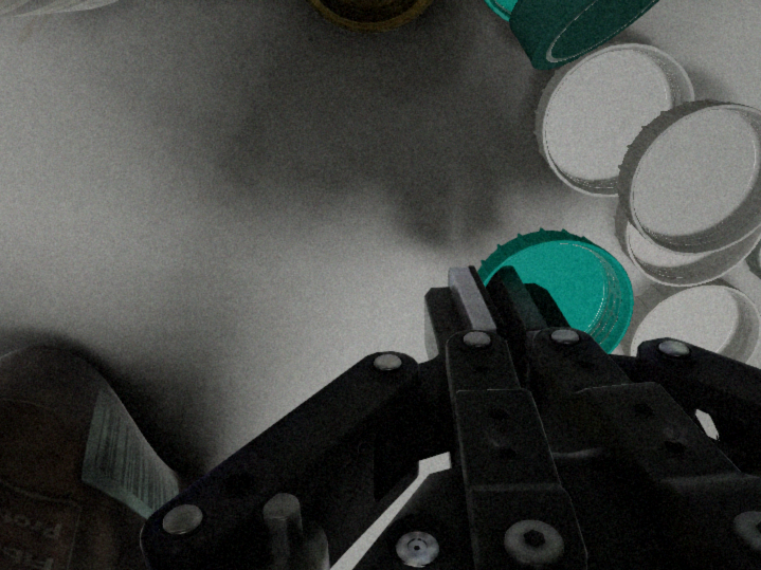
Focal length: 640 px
- wrist-cam vertical offset from the tool axis to the white cap at (713, 188): up by 1.0 in
- the white cap at (713, 188) depth along approach from the gripper tips: 0.7 in
- L/R of the white cap at (713, 188) w.r.t. gripper: right
